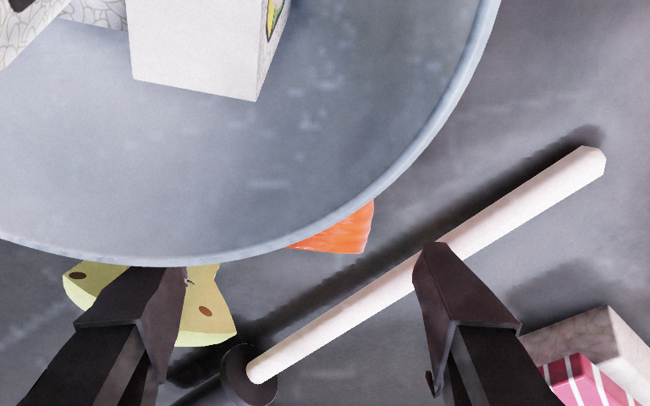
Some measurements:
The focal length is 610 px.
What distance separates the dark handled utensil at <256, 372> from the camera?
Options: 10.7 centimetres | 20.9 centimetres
20.9 centimetres
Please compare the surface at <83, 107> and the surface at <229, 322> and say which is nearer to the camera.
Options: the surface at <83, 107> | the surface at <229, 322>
the surface at <83, 107>
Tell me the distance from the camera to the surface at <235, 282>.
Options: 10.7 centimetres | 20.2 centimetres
20.2 centimetres
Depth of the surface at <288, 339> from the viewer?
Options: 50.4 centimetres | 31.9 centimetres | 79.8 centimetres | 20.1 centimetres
20.1 centimetres
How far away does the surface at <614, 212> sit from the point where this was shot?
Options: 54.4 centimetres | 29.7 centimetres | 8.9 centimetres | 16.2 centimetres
16.2 centimetres
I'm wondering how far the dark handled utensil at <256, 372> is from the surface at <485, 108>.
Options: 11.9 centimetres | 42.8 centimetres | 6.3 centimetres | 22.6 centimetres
11.9 centimetres
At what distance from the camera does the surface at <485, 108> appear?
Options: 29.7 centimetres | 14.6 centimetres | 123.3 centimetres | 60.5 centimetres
14.6 centimetres
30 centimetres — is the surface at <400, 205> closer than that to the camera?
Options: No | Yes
Yes
